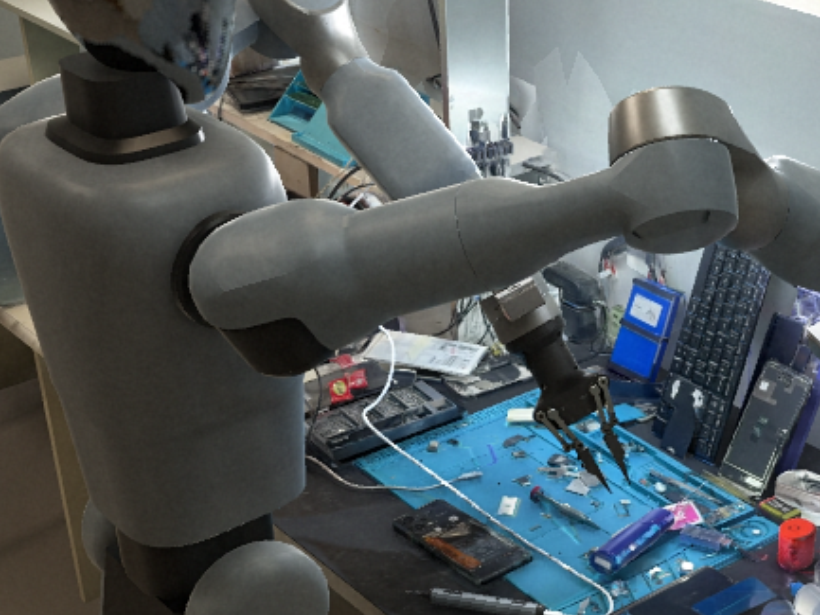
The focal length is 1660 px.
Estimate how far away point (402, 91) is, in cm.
179.1
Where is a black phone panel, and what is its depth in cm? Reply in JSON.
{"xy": [747, 462], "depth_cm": 199.1}
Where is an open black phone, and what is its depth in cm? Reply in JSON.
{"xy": [434, 532], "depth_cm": 189.0}
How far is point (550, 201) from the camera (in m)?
1.232
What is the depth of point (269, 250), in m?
1.281
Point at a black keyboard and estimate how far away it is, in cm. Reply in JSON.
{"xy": [739, 294], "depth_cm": 200.9}
